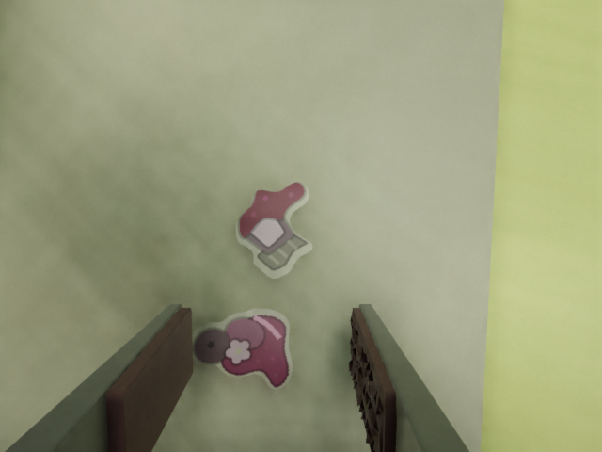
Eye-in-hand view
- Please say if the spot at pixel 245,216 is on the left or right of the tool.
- Left
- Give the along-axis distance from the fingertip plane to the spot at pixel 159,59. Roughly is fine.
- 2 inches
